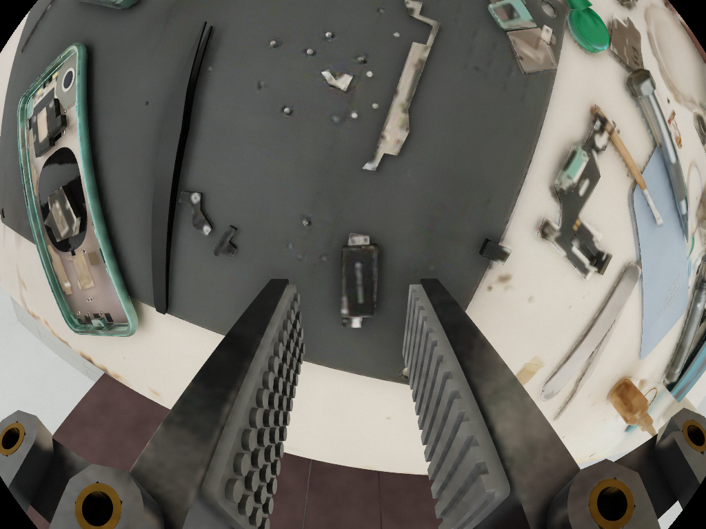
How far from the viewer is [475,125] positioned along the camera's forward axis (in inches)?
3.20

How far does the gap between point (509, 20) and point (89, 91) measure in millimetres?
175

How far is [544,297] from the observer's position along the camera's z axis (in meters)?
0.11

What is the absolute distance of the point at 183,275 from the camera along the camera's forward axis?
0.337 feet

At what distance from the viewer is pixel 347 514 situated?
31.77 inches

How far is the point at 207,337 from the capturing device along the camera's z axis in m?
0.12

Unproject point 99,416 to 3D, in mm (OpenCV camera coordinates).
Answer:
(-1069, 641, 729)

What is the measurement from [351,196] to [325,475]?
126.0cm

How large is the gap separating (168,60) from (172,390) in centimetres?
16.9

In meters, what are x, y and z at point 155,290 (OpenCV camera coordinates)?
(-0.086, 0.011, 0.102)

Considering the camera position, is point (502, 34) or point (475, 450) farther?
point (502, 34)

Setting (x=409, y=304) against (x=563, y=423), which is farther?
(x=563, y=423)

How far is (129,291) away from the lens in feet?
0.35

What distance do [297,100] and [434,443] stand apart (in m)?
0.10

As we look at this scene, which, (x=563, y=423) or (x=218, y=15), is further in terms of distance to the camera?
(x=563, y=423)

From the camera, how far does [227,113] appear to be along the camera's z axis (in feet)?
0.26

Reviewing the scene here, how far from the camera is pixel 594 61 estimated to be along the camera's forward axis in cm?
6.7
